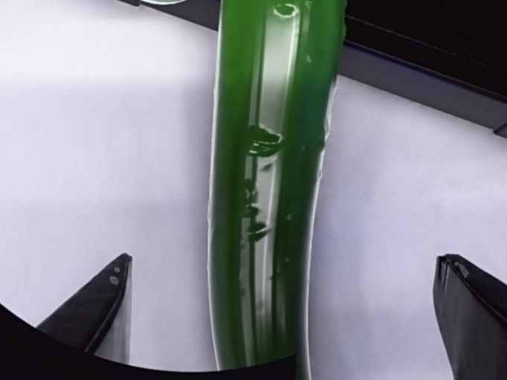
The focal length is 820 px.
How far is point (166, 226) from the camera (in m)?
0.22
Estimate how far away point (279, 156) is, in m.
0.19
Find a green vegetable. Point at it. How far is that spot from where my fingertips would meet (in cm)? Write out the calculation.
Where the fingertips would meet: pixel (285, 288), depth ≈ 14.3 cm
Green vegetable: pixel (277, 190), depth ≈ 19.3 cm
Forward = object depth − fingertip depth = 19.3 − 14.3 = 5.0 cm
Right of the fingertips ≈ 0.3 cm
Down from the fingertips ≈ -1.3 cm
Distance = √(forward² + right² + down²) = √(5.0² + 0.3² + (-1.3)²) = 5.2 cm
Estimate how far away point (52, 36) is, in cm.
23.3
